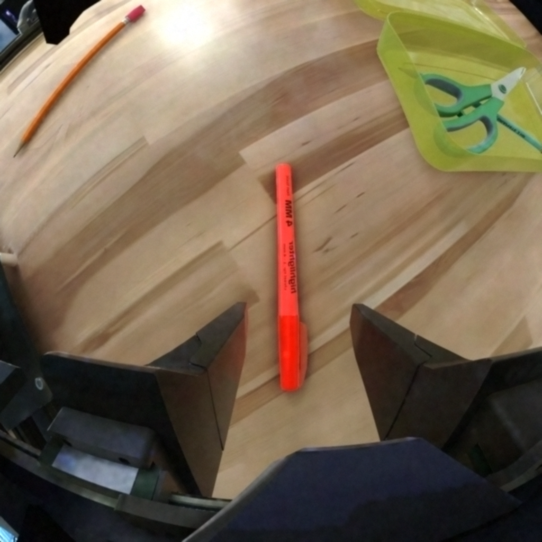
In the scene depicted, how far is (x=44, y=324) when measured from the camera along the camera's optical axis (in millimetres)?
165

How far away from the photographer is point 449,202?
0.17m

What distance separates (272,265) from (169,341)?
8.1 centimetres

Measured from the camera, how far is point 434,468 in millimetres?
21

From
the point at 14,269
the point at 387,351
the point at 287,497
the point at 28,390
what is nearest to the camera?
the point at 287,497

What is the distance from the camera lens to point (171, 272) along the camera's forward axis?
0.17 metres

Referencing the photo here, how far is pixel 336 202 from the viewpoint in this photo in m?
0.17

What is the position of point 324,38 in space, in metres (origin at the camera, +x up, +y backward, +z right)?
(0.196, -0.176, 0.045)

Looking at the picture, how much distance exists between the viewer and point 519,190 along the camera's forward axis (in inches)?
6.67

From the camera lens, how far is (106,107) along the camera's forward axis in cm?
17.3

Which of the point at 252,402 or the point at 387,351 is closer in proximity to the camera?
the point at 387,351

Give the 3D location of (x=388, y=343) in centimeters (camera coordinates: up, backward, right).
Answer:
(-2.1, -7.6, 3.5)

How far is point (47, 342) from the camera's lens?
0.539 feet

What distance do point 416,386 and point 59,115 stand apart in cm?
30.7

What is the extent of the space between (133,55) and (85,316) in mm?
226

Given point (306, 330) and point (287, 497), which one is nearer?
point (287, 497)

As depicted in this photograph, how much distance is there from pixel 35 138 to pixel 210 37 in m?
0.18
